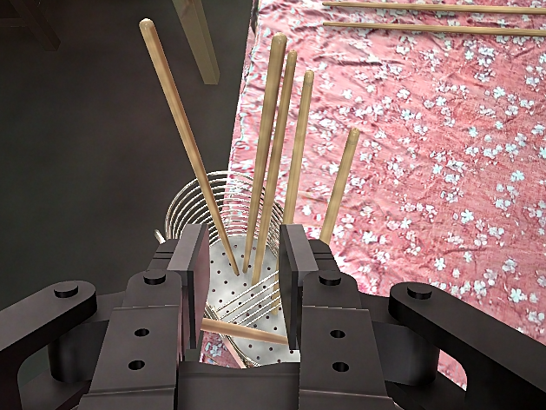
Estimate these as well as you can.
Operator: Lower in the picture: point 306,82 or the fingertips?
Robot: The fingertips.
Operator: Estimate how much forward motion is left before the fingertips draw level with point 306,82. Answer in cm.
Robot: About 10 cm.
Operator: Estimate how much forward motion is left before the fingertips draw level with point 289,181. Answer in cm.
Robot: About 15 cm.
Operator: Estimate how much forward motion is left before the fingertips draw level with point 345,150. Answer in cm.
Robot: About 8 cm.
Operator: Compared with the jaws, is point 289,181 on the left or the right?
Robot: Right.
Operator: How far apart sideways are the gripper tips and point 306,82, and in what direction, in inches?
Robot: Right 1 in.
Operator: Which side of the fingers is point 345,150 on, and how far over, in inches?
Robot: Right 2 in.
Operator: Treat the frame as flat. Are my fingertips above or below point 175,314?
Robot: Above.
